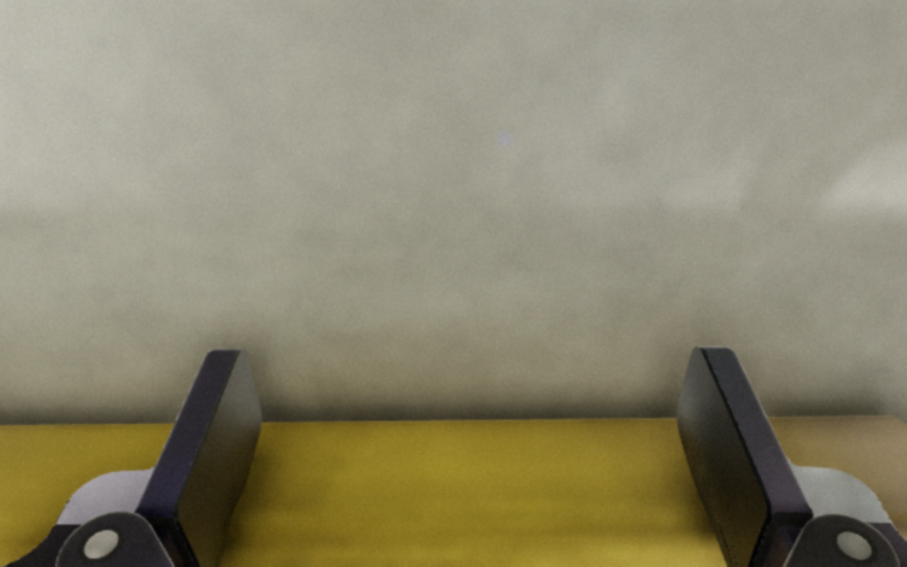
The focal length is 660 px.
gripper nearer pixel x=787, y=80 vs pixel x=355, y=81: Pixel x=355, y=81.
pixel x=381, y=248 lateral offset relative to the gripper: Left: 2 cm.
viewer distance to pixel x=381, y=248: 14 cm.
